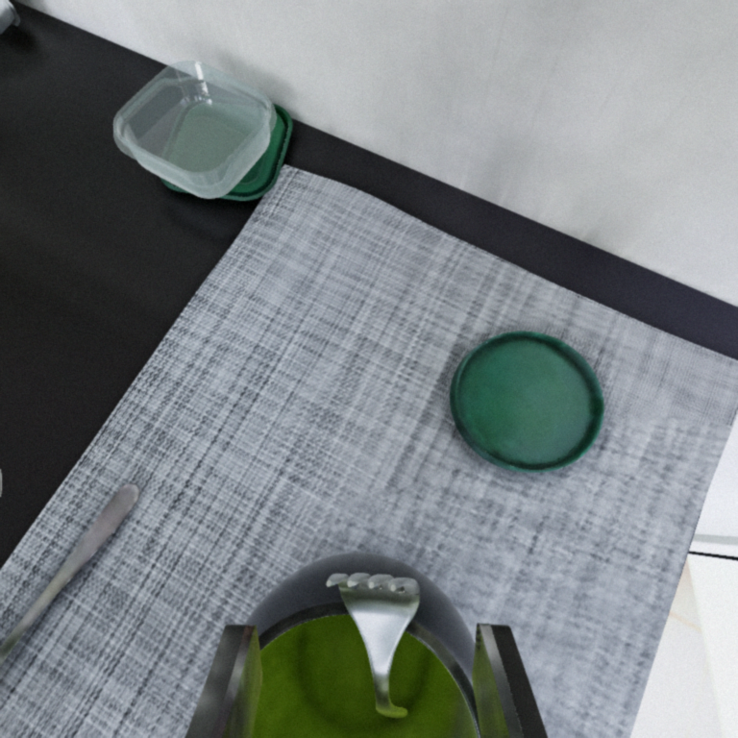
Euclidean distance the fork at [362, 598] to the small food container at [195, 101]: 360 mm
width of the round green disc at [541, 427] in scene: 91 mm
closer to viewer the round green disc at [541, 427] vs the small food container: The round green disc
